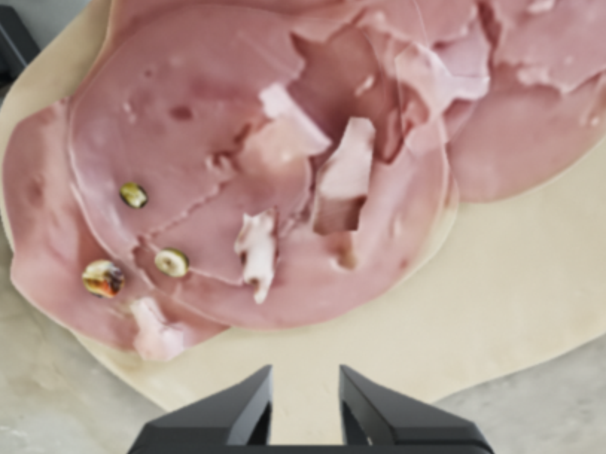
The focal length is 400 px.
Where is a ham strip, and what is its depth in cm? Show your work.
Location: (346, 198)
Edge pixels: (317, 173), (369, 180)
Size in pixels = √((369 - 317)² + (180 - 173)²) = 52 px
Actual size ≈ 2.1 cm
Distance from the camera = focal length × actual size / size in pixels = 400 × 2.1 / 52 = 16.2 cm
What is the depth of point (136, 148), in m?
0.157
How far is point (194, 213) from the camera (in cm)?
17.0
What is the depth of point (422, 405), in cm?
9.6
